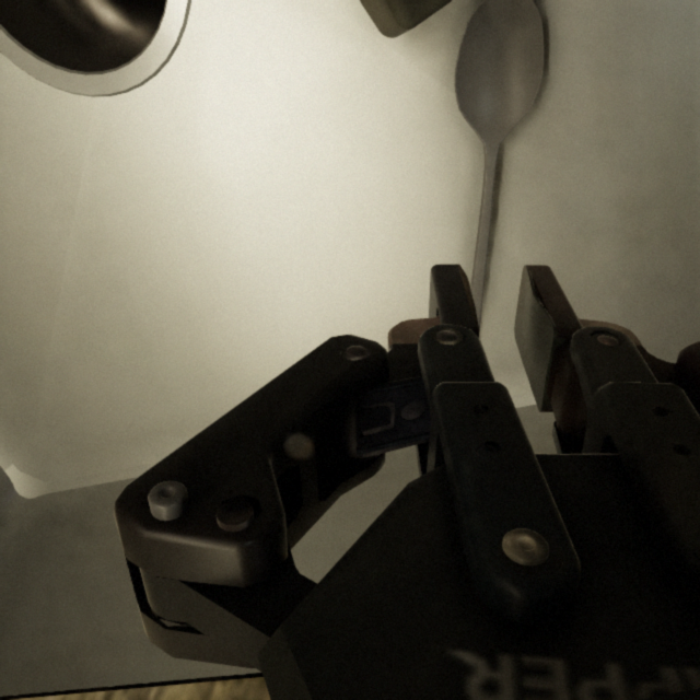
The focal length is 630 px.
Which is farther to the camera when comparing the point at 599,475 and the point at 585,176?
the point at 585,176

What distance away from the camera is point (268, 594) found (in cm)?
8.3

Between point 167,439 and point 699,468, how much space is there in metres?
0.307

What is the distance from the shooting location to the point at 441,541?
0.082 meters

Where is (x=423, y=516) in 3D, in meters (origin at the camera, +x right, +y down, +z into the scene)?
(0.010, 0.023, 0.087)

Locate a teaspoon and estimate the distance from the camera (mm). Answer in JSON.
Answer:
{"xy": [490, 59], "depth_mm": 235}

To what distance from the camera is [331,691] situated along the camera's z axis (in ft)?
0.215

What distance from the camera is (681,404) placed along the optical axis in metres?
0.097

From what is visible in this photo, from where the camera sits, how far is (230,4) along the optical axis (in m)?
0.238

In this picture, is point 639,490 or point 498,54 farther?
point 498,54

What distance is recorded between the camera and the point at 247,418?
10.2 cm

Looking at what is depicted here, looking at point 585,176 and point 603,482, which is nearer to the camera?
point 603,482

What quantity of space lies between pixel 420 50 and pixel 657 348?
0.555ft

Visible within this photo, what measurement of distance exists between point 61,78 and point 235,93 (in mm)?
71

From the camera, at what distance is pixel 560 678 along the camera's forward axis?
66 mm

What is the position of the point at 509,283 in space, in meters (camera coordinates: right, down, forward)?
(0.071, -0.030, 0.284)

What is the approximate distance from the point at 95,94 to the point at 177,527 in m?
0.232

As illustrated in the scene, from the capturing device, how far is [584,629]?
0.071 meters
